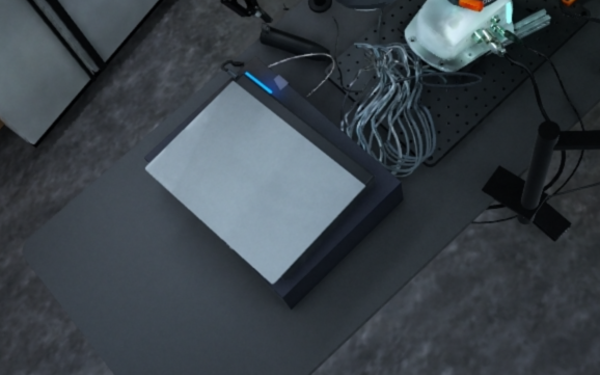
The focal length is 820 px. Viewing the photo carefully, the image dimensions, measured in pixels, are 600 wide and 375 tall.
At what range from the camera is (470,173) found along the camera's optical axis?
1568 millimetres

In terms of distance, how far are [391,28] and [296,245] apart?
543 millimetres

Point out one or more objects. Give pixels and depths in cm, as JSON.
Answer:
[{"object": "light grey rectangular panel", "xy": [306, 192], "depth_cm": 145.9}, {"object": "black cylinder", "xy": [272, 41], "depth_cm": 171.0}]

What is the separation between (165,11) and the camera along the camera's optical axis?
3.000 metres

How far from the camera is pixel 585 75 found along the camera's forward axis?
5.262 feet

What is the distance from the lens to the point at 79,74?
277.6cm

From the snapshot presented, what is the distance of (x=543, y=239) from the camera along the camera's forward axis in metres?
2.479

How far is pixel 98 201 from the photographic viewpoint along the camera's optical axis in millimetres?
1677

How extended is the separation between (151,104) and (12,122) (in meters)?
0.475

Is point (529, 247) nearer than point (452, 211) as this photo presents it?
No

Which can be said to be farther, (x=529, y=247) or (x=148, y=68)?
(x=148, y=68)

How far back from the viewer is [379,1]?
113.0 centimetres

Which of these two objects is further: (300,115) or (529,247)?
(529,247)

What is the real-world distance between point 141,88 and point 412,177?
156.6cm

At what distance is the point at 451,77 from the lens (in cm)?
163.2

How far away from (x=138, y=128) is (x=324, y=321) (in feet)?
5.049

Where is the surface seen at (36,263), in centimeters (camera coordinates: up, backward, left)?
(-15.3, -164.8, 53.0)

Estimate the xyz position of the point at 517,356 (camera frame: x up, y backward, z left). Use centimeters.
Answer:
(-48.8, -237.4, -62.7)
